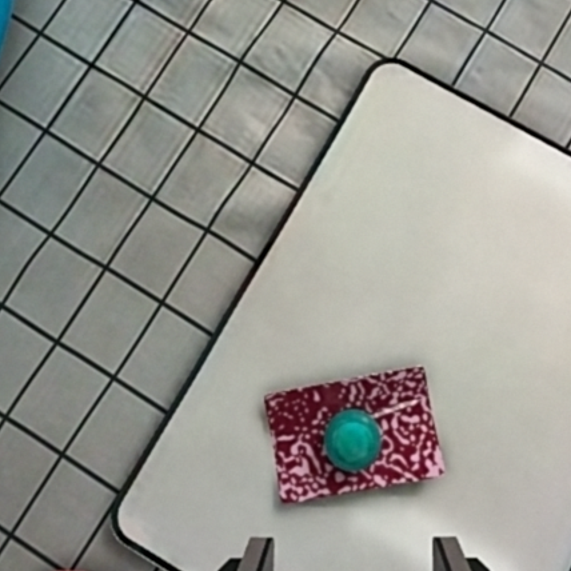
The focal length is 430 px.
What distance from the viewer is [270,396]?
24.5 cm

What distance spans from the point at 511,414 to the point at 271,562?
0.15 metres

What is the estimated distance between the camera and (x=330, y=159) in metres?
0.24

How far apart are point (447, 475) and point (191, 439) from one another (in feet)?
0.45

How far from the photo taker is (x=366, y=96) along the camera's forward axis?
0.757 feet

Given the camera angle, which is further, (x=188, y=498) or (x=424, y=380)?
(x=188, y=498)

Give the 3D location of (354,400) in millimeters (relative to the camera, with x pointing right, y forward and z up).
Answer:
(38, 240, -59)

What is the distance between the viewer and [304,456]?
248mm

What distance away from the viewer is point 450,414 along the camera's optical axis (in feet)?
0.78

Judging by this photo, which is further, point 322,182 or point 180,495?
point 180,495

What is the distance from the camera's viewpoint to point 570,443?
0.23 metres

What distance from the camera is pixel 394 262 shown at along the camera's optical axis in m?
0.23

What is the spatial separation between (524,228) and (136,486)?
251mm

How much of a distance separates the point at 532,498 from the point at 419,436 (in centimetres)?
6.8

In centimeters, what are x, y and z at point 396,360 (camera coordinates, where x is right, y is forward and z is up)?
(6.2, 23.8, -3.9)

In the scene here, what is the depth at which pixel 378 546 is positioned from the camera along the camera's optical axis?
0.25 meters

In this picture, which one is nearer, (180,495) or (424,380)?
(424,380)
